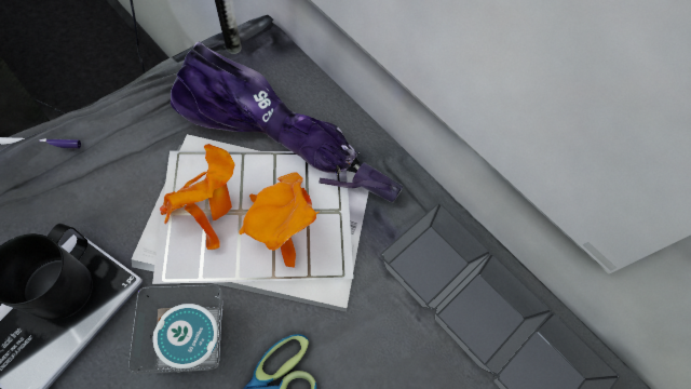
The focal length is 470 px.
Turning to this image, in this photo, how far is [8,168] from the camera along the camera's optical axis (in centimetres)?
68.9

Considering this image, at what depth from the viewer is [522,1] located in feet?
1.520

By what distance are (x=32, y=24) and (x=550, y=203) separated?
191.9cm

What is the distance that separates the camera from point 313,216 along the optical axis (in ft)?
1.969

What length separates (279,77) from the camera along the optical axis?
2.731ft

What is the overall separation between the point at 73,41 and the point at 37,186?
126.9 centimetres

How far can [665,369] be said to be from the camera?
0.613 meters

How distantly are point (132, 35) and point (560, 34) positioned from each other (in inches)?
67.04

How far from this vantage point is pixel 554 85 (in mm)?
491

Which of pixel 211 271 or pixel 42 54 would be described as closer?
pixel 211 271

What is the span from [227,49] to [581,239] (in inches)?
25.52

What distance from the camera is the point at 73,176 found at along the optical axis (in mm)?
710

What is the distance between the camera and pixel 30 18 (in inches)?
68.34

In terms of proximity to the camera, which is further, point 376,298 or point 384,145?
point 384,145

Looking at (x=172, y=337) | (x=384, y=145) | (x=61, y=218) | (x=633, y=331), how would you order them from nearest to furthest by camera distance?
(x=172, y=337) → (x=633, y=331) → (x=61, y=218) → (x=384, y=145)

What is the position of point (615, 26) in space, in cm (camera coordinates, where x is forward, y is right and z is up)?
(40.8, 23.6, 14.6)

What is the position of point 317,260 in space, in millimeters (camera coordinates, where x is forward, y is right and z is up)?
(685, -40, -97)
